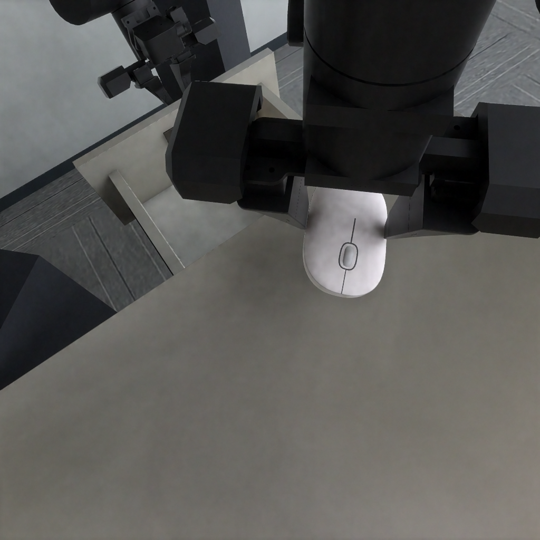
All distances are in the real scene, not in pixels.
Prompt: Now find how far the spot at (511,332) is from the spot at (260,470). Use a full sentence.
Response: The vector from the spot at (260,470) to the spot at (511,332) has a length of 19.5 cm.

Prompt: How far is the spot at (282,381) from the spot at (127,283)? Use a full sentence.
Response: From the spot at (282,381) to the spot at (127,283) it is 103.0 cm.

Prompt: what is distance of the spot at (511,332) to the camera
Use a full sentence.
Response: The distance between the lens and the spot at (511,332) is 27.5 cm.

